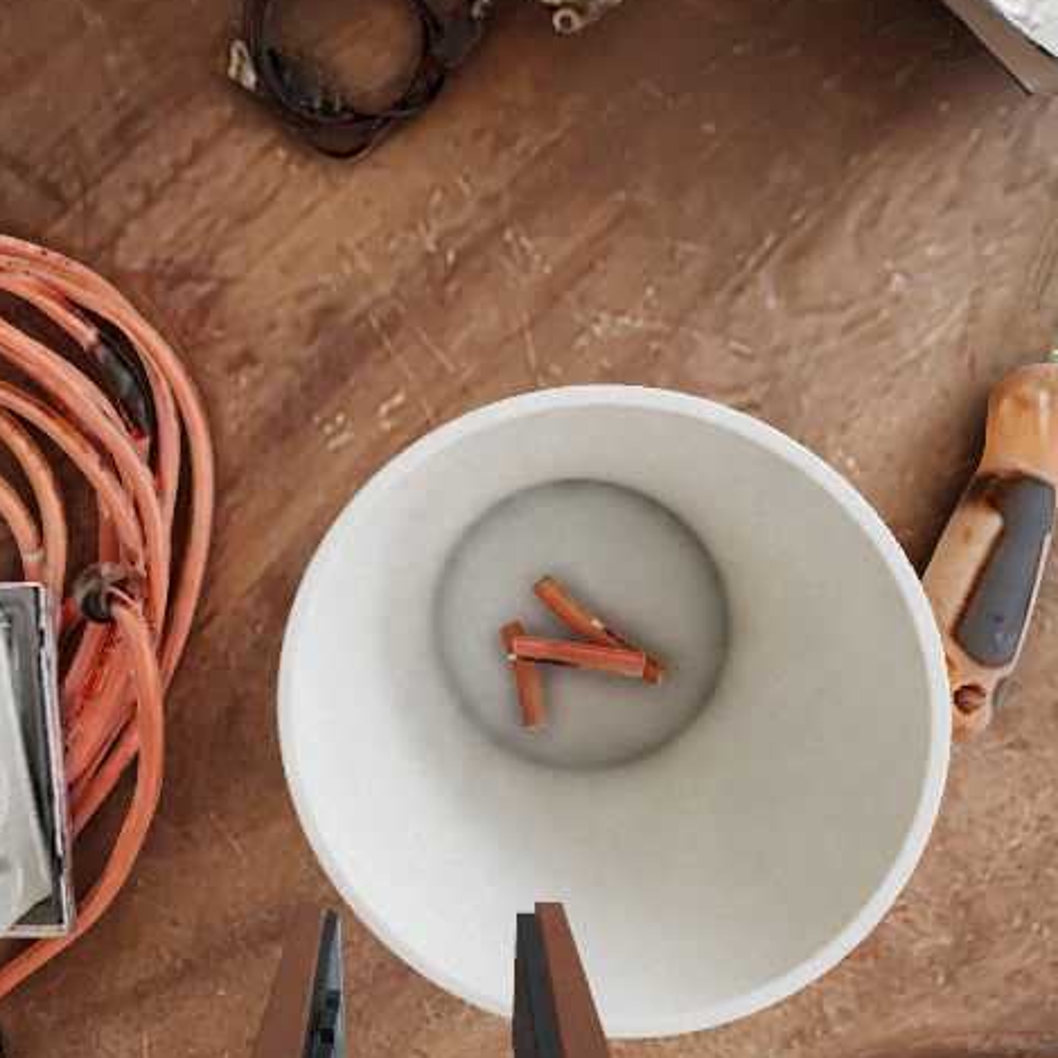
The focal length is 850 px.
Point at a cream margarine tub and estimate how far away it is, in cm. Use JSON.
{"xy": [781, 614], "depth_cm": 23.4}
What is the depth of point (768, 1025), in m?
0.290
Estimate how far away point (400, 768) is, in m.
0.232
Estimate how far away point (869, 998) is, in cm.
28.5
